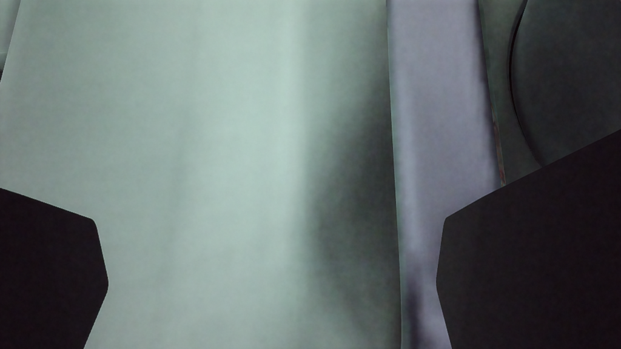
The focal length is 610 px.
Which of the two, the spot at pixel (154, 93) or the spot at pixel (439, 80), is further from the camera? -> spot at pixel (154, 93)
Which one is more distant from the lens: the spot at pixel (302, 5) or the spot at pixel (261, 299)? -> spot at pixel (302, 5)
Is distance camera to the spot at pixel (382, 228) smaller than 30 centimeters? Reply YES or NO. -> YES
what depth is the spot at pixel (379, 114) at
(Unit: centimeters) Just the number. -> 18.6
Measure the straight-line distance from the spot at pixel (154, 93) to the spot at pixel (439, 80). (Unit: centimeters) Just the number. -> 9.5
